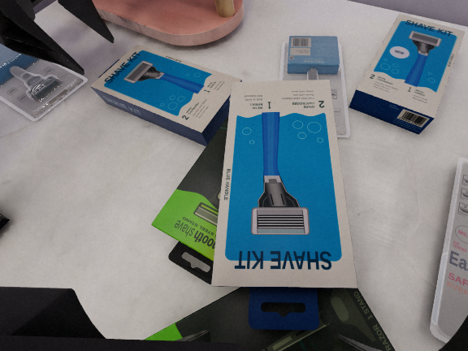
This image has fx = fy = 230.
Question: Are your fingers closer to the surface at (19, 153) or the surface at (316, 84)?
Answer: the surface at (316, 84)

